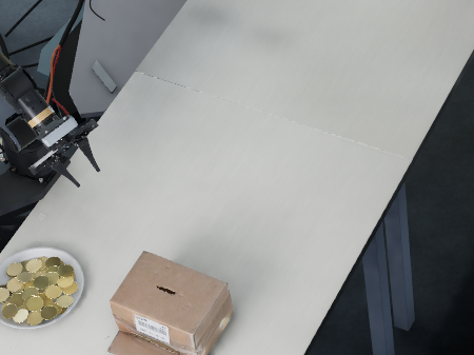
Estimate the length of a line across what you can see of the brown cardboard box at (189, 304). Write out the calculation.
Actual size: about 24.3 cm
Opposite edges: (109, 301), (233, 307)
Size in the image = sqrt((233 - 109)^2 + (307 - 301)^2) = 124 px
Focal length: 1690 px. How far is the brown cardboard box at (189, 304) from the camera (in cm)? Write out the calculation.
Distance = focal length * actual size / size in the image = 1690 * 24.3 / 124 = 331.2 cm
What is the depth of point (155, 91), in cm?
377.6
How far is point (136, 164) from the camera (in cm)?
364.1
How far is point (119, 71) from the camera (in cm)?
429.0
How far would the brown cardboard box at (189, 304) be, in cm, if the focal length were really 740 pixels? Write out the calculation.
Distance = focal length * actual size / size in the image = 740 * 24.3 / 124 = 145.0 cm
